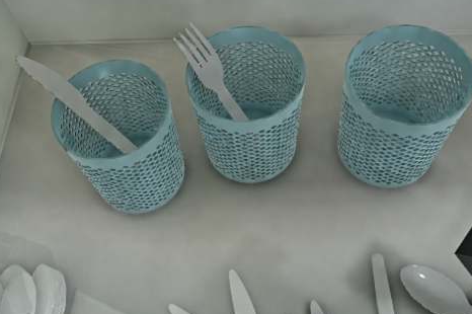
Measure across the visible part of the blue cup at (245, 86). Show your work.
Actual size ≈ 13.4 cm
Endpoints: (245, 26), (245, 182)
Apparent size = 182 − 26 = 156 px
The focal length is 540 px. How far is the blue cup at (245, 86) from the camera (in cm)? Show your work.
Distance = focal length × actual size ÷ apparent size = 540 × 13.4 ÷ 156 = 46.4 cm
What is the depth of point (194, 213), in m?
0.481
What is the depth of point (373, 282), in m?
0.434
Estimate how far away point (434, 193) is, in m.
0.464
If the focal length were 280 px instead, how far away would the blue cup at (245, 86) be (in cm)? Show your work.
Distance = focal length × actual size ÷ apparent size = 280 × 13.4 ÷ 156 = 24.1 cm
